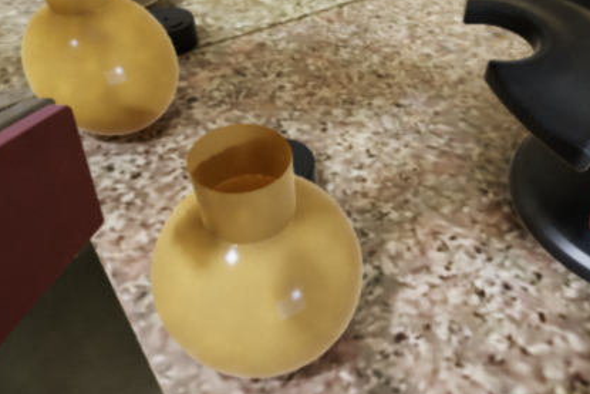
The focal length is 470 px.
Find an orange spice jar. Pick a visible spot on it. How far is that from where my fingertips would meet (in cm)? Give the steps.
Where the fingertips would meet: at (346, 168), depth ≈ 7.9 cm
Orange spice jar: at (114, 39), depth ≈ 24.6 cm
Ahead = object depth − fingertip depth = 24.6 − 7.9 = 16.7 cm
Right of the fingertips ≈ -12.3 cm
Down from the fingertips ≈ -8.5 cm
Total distance = √(ahead² + right² + down²) = √(16.7² + (-12.3)² + (-8.5)²) = 22.4 cm
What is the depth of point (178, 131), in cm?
29.8
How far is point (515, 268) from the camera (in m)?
0.239
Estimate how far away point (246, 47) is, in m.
0.367
